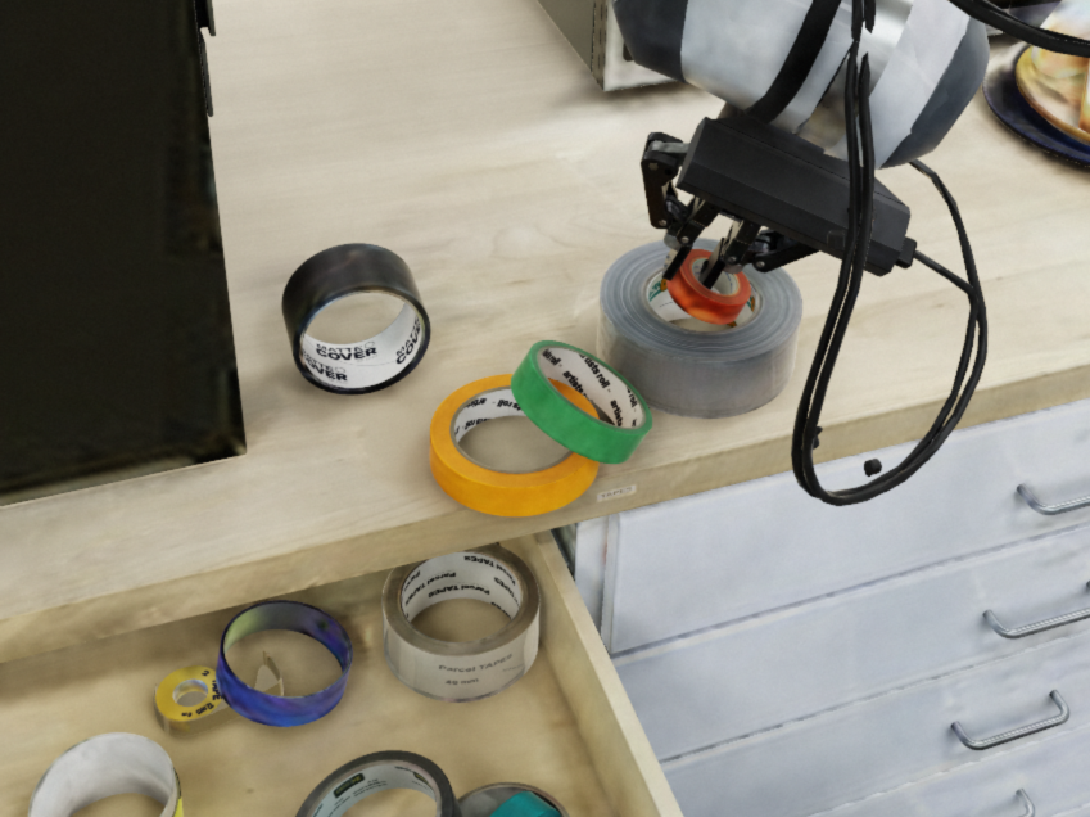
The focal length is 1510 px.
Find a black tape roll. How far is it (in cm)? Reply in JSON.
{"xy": [407, 334], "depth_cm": 100.8}
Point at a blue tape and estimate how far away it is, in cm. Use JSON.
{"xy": [283, 619], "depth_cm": 101.0}
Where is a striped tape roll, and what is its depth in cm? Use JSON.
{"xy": [117, 762], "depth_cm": 89.3}
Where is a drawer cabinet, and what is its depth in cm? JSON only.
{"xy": [682, 576], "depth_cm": 103.4}
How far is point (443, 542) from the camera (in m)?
0.93
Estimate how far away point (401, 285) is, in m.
0.96
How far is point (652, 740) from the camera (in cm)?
113.1
